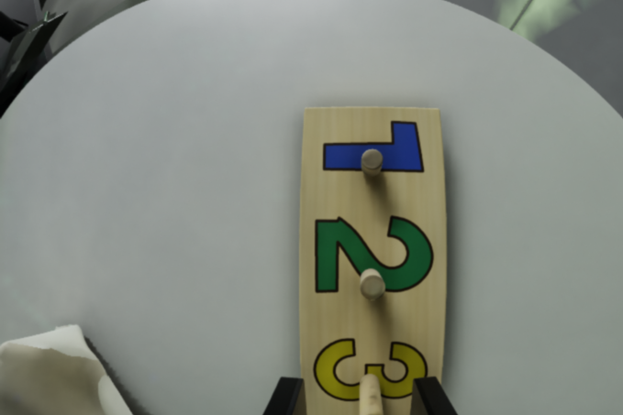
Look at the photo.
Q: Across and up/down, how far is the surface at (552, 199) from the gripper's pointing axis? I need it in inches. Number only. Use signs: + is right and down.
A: (3.6, -2.6)
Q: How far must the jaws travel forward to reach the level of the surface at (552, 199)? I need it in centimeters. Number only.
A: 3.8
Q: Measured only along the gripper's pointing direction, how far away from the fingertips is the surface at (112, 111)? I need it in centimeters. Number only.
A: 4.5
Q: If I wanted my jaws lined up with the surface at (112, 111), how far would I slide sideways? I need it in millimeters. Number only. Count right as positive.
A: -143
